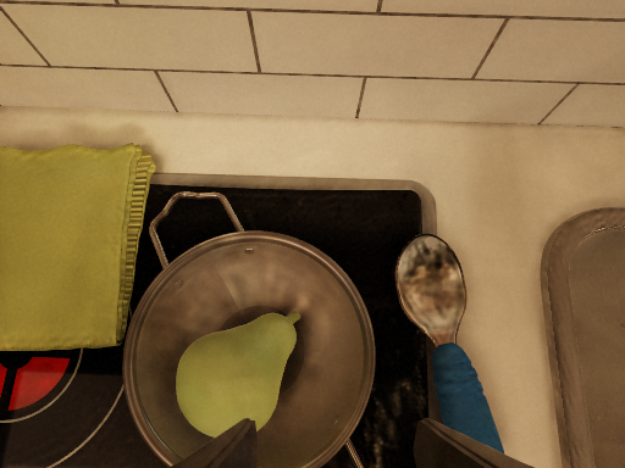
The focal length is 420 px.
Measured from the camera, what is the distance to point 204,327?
0.607 ft

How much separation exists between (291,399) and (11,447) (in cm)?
11.9

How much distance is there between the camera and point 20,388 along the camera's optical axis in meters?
0.182

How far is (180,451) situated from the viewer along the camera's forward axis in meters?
0.151

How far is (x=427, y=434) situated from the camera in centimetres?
8.8

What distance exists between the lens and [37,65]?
192 millimetres

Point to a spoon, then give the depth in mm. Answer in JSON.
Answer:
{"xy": [444, 288], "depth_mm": 192}

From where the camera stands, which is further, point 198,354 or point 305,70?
point 305,70

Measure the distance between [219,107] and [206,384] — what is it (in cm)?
14.2

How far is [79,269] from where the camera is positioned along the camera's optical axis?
191 millimetres

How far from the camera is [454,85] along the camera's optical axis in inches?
7.68

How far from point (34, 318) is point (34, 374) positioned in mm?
25

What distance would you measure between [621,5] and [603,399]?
21.3 cm

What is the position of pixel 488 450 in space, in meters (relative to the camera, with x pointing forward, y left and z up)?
(0.068, -0.029, -0.036)

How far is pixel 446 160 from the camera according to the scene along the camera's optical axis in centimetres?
21.8

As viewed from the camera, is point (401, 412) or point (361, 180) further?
point (361, 180)

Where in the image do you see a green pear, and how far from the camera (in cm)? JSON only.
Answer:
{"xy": [239, 360], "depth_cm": 14.6}

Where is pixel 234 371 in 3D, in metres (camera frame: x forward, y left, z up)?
(0.143, 0.027, -0.047)
